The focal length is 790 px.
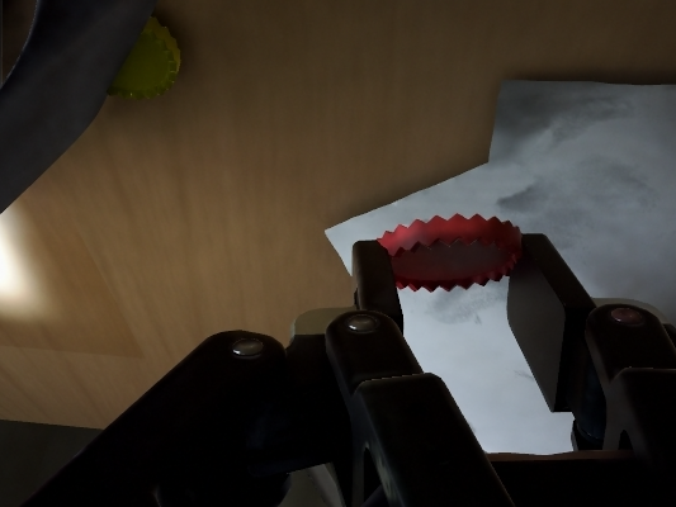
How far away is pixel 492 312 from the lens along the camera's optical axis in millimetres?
270

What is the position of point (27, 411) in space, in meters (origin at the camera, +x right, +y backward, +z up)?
(-0.206, -0.523, -0.105)

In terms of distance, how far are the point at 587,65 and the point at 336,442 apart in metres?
0.136

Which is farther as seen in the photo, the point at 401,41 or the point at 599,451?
the point at 401,41

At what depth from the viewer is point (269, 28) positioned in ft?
0.699

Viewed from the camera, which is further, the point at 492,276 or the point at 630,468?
the point at 492,276

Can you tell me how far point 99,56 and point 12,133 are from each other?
0.100 feet

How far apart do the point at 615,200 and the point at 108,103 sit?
160 millimetres

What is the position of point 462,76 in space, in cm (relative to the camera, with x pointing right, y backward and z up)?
(3.5, -22.1, 5.0)

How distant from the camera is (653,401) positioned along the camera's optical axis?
0.326 feet

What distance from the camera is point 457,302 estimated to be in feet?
0.909

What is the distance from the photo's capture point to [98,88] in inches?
8.57

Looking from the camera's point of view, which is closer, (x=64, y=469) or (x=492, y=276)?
(x=64, y=469)

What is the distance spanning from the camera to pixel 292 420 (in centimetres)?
12.1

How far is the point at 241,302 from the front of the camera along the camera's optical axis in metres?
0.355

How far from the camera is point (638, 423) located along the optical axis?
9.8 centimetres

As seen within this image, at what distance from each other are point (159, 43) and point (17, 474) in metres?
1.083
